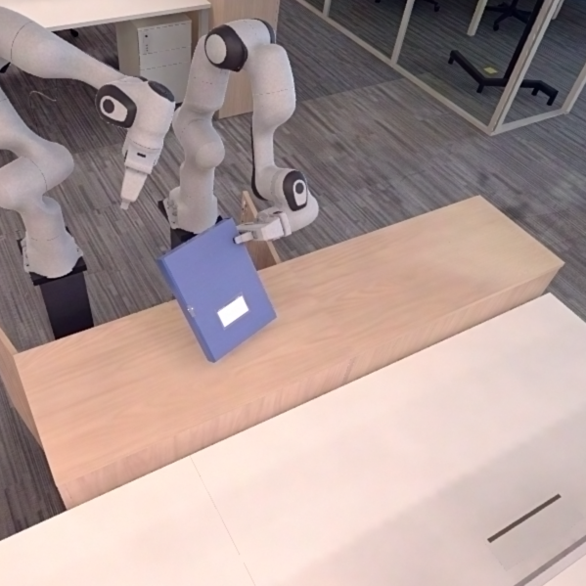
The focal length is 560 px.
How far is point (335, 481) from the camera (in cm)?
152.5
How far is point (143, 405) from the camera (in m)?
1.478
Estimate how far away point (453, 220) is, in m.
2.069
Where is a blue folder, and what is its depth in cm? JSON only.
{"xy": [227, 317], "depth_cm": 150.5}
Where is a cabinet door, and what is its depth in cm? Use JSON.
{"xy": [6, 353], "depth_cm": 167.9}
